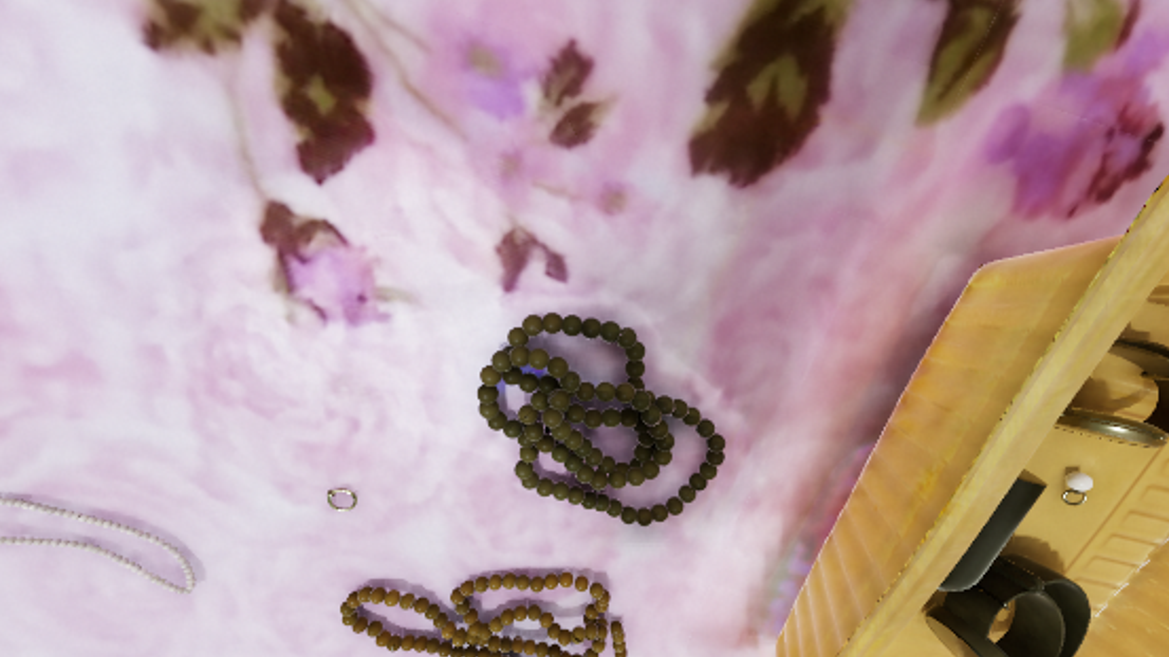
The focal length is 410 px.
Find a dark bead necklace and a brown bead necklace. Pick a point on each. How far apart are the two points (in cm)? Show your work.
Dark bead necklace: at (639, 472), depth ~ 17.8 cm
Brown bead necklace: at (489, 641), depth ~ 21.3 cm
Difference in the image plane ~ 12.3 cm
Depth difference = 21.3 - 17.8 = 3.5 cm
Straight-line distance = sqrt(difference in the image plane**2 + depth difference**2) = sqrt(12.3**2 + 3.5**2) = 12.8 cm
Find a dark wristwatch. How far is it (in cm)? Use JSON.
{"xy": [1024, 579], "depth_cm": 18.2}
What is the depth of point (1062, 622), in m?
0.19
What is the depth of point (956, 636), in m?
0.19
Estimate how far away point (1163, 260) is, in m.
0.09
